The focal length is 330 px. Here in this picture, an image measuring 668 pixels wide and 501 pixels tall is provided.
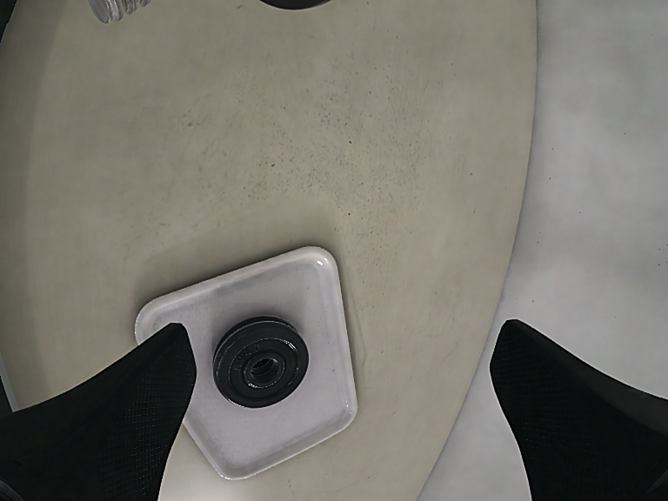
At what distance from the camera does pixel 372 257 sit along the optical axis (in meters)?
0.353

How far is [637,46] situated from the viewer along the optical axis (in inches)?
11.22

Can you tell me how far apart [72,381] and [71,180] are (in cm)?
17.7

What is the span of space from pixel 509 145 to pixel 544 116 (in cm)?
11.7

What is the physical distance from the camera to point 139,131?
0.668 feet

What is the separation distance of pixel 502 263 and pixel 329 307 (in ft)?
1.158

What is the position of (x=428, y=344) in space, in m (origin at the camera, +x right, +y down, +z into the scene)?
(0.140, 0.140, 0.456)

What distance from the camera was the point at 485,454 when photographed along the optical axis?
0.527 meters

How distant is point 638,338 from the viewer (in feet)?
1.057

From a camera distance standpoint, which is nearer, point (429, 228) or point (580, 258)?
point (429, 228)

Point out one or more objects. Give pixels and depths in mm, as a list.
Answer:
- black weight plate (289,362): 292 mm

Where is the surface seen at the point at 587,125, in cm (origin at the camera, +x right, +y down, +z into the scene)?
(41.4, -20.4, 39.3)

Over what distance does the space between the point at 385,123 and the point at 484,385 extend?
52.1cm

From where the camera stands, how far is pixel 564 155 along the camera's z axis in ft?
1.431

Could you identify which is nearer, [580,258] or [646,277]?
[646,277]

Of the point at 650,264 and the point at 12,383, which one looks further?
the point at 650,264

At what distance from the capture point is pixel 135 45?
7.10 inches

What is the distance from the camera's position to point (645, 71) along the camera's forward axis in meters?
0.286
